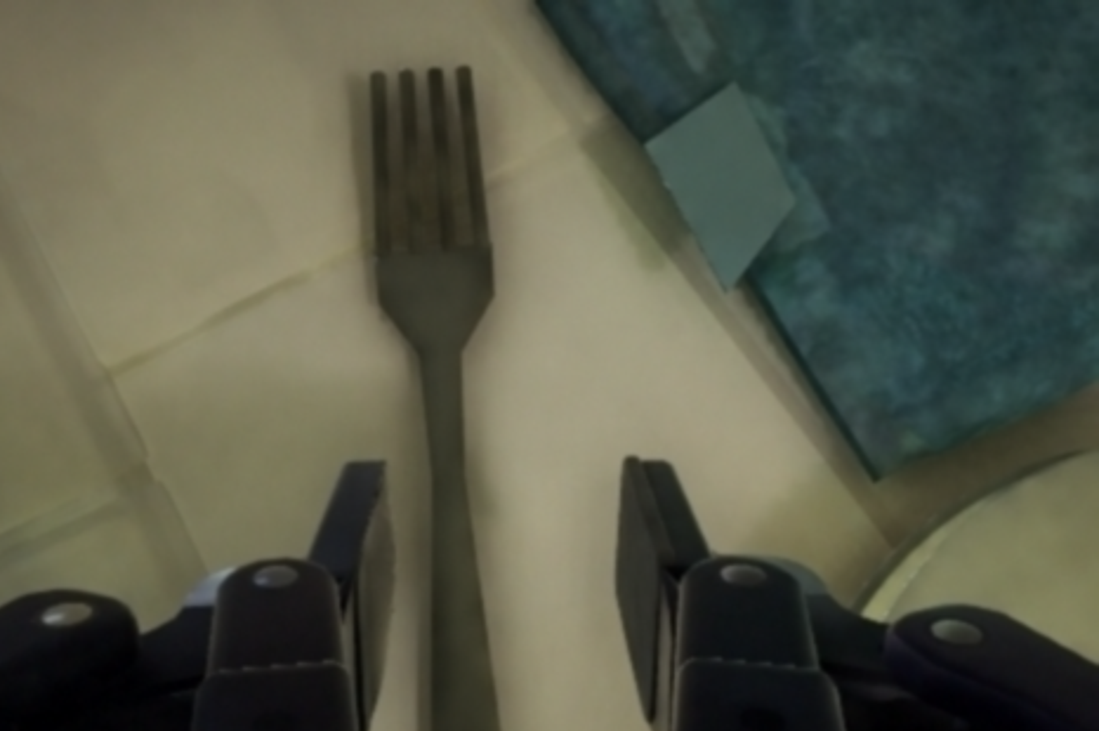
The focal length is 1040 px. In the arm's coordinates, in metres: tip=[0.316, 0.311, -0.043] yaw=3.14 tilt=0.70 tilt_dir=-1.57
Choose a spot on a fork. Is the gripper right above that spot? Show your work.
Fork: pixel (423, 307)
Where the gripper would land: (508, 574)
Gap right in the image ≈ -0.016 m
Gap up in the image ≈ 0.050 m
Image right, in the arm's axes = (cos(yaw), sin(yaw)) = (cos(3.14), sin(3.14)) = (-1.000, 0.002)
Image up, in the arm's axes = (-sin(yaw), cos(yaw)) = (-0.002, -1.000)
Move = gap right * image right + gap up * image up = -0.016 * (-1.000, 0.002) + 0.050 * (-0.002, -1.000) = (0.016, -0.050) m
Goal = tip + move = (0.316, 0.311) + (0.016, -0.050) = (0.332, 0.261) m
Distance to move = sqrt(0.016^2 + (-0.050)^2) = 0.052 m
Lined up (within 0.02 m)? 0.052 >= 0.02, so no
